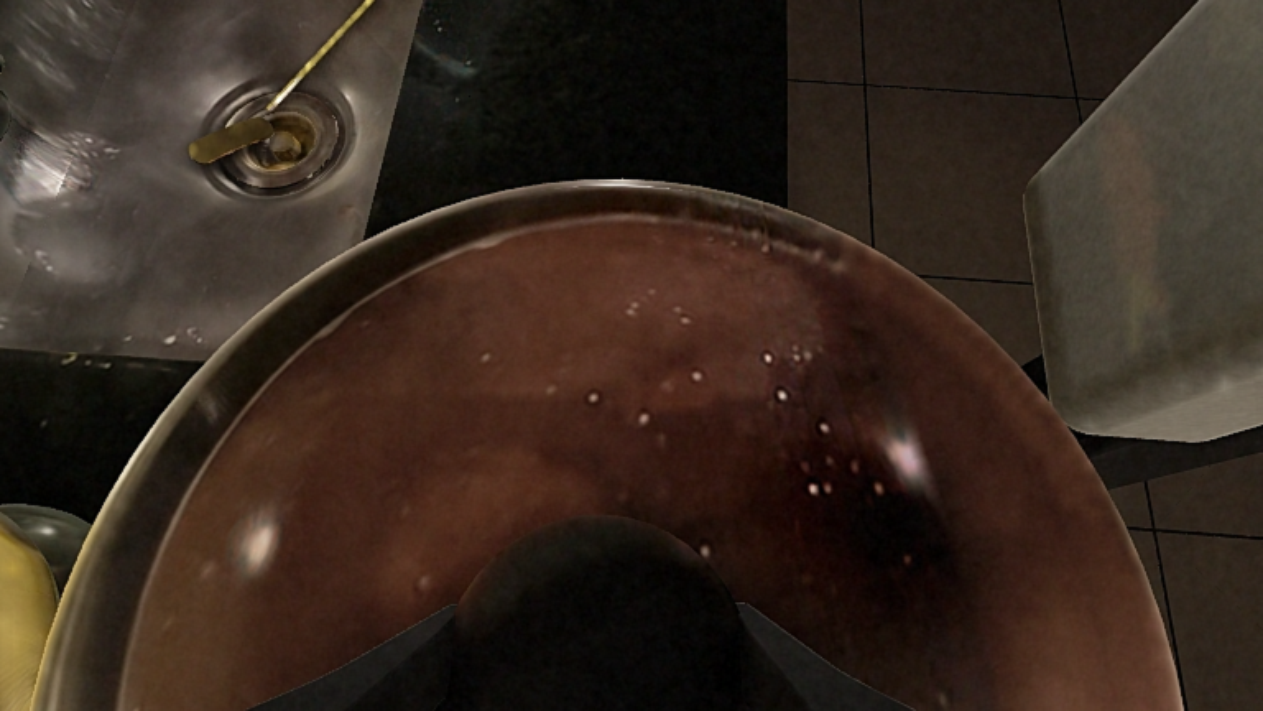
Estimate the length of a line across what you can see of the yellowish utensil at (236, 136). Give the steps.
True span ≈ 5.8 cm
Opposite edges: (191, 156), (269, 123)
Apparent span = √((269 − 191)² + (156 − 123)²) = 85 px
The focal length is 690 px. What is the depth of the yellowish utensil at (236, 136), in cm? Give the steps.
Depth = focal length × true span / apparent span = 690 × 5.8 / 85 = 47.1 cm
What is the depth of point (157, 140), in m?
0.488
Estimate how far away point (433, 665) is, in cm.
9.0
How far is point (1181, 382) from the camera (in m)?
0.303
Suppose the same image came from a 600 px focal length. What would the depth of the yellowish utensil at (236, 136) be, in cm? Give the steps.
Depth = focal length × true span / apparent span = 600 × 5.8 / 85 = 40.9 cm
